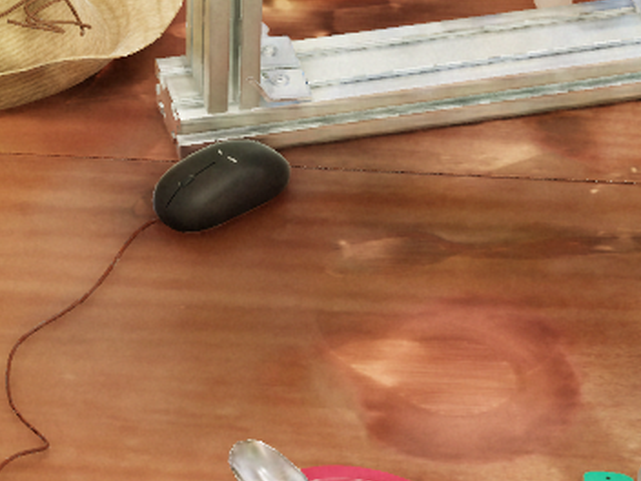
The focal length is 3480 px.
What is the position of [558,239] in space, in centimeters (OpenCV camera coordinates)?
(16.9, -0.1, 247.7)

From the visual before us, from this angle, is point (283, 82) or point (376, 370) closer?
point (376, 370)

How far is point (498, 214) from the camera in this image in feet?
8.201

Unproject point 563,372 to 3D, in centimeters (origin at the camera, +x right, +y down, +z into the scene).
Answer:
(16.5, 9.0, 235.7)

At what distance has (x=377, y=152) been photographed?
8.390ft

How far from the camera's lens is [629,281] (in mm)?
2440

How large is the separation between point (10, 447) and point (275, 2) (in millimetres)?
566

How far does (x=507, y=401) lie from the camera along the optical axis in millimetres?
2331

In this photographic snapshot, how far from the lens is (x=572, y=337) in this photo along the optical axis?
238.7 cm

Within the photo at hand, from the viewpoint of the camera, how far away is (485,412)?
2.321 meters

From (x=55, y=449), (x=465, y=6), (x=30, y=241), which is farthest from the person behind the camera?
(x=465, y=6)

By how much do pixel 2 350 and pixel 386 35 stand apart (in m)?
0.427

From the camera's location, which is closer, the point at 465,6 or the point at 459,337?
the point at 459,337

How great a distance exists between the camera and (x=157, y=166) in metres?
2.535

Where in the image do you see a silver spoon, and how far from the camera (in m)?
(281,480), 2.179 m

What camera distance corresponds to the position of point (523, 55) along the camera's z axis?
2593 mm

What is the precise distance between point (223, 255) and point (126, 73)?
0.238m

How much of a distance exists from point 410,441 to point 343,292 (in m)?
0.165
